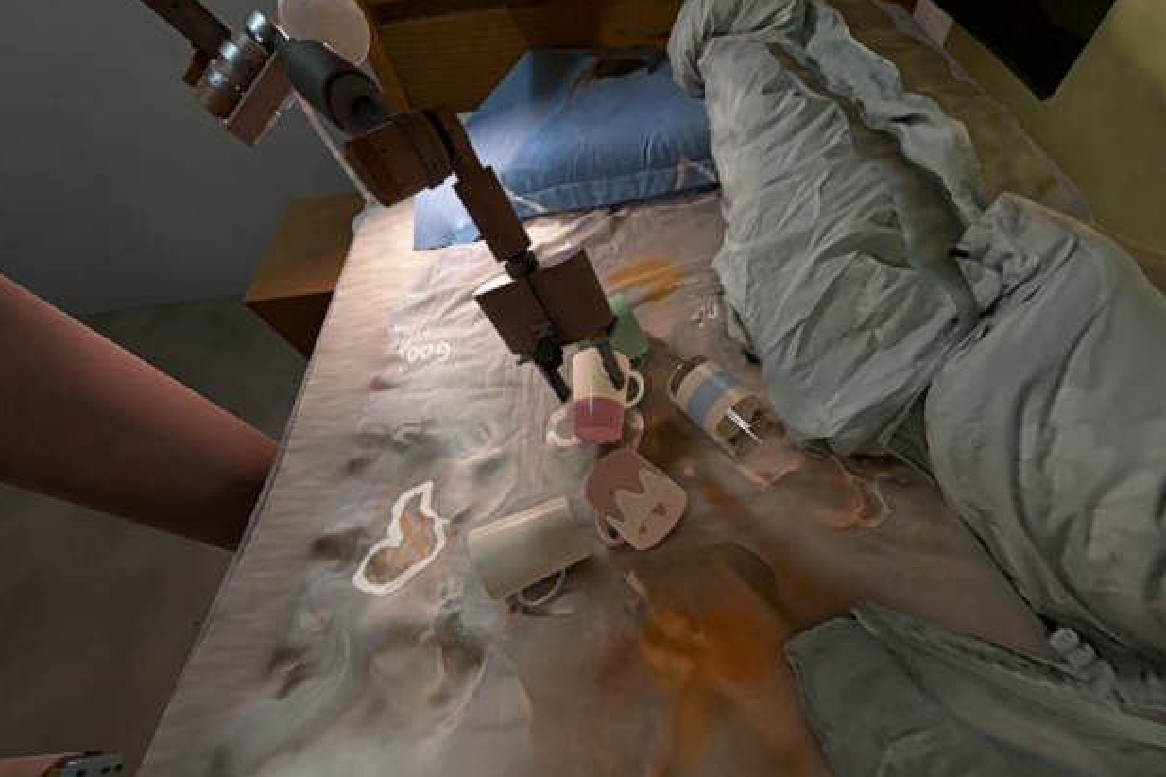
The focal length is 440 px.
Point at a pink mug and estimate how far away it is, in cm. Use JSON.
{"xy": [622, 483], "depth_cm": 47.3}
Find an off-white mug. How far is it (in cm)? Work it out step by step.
Location: (516, 566)
Endpoints: (478, 577), (583, 538)
Span in pixels = sqrt((583 - 478)^2 + (577 - 538)^2) = 112 px
True span: about 11.2 cm
Distance = focal length * true span / span in pixels = 440 * 11.2 / 112 = 44.0 cm
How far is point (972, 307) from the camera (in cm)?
46.4
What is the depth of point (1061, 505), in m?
0.357
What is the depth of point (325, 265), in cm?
91.4
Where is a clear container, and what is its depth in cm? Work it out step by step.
Location: (700, 386)
Endpoints: (677, 366), (763, 442)
Span in pixels = sqrt((763 - 677)^2 + (442 - 366)^2) = 115 px
True span: about 14.8 cm
Distance = focal length * true span / span in pixels = 440 * 14.8 / 115 = 56.6 cm
